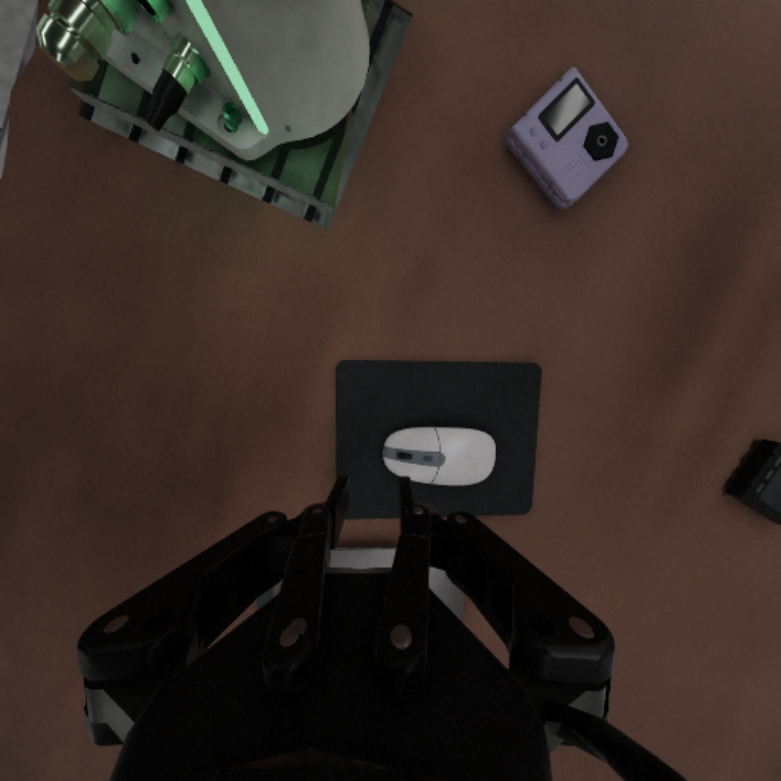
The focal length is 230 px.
Need to align with the light purple gadget @ (578, 151): what's my horizontal and vertical correction?
Options: 181 mm left, 275 mm up | 181 mm right, 275 mm down | 181 mm left, 275 mm down | 181 mm right, 275 mm up
181 mm right, 275 mm up
Work out how the tool tip must move in its own frame to touch pixel (144, 217).
Options: 207 mm right, 215 mm down, 71 mm forward | 207 mm left, 215 mm down, 71 mm forward | 207 mm right, 215 mm up, 71 mm forward | 207 mm left, 215 mm up, 71 mm forward
207 mm left, 215 mm up, 71 mm forward
How should the jaws travel relative to themselves to get to pixel (613, 360)?
Options: 248 mm right, 90 mm down, 96 mm forward | 248 mm left, 90 mm down, 96 mm forward | 248 mm left, 90 mm up, 96 mm forward | 248 mm right, 90 mm up, 96 mm forward
248 mm right, 90 mm up, 96 mm forward
Pick whichever of pixel (517, 536) and the white computer mouse @ (459, 456) is closer to the fingertips.
Options: the white computer mouse @ (459, 456) | pixel (517, 536)
the white computer mouse @ (459, 456)
If the hand keeps moving straight where it points, how far until the fingertips are level with the light purple gadget @ (578, 151)?
Options: 43 mm | 75 mm
75 mm
